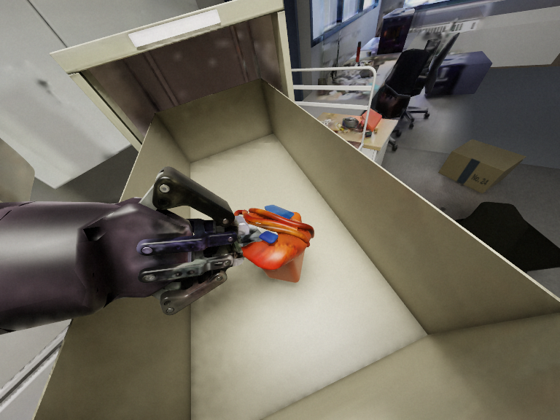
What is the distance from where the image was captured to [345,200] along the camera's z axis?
0.30 m

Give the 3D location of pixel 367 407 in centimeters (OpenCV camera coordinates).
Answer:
(5.0, 11.2, 9.9)

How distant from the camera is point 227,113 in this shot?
1.794 ft

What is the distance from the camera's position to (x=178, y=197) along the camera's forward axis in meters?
0.12

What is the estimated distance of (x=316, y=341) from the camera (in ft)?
0.79

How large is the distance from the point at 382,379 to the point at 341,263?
17.4 cm

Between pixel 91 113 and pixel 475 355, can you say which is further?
pixel 91 113

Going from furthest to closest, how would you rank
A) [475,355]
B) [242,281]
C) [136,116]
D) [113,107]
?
[136,116], [113,107], [242,281], [475,355]

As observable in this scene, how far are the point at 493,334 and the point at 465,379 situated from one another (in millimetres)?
71

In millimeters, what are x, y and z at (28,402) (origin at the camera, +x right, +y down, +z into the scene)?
(-597, 457, 413)

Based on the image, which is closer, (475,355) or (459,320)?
(475,355)

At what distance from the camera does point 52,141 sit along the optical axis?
24.81 inches

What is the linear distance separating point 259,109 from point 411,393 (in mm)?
655

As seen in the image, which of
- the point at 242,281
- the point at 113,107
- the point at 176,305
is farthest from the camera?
the point at 113,107

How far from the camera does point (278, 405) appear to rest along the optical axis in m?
0.21

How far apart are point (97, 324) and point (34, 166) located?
87.4 centimetres

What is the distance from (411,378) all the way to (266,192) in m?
0.39

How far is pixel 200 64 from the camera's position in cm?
83.9

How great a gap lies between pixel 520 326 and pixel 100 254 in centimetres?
26.5

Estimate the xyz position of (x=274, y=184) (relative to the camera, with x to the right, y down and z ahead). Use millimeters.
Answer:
(-15, -67, 463)

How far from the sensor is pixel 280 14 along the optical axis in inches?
12.43

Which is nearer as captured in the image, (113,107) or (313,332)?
(313,332)

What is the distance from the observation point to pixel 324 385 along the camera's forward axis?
214 mm
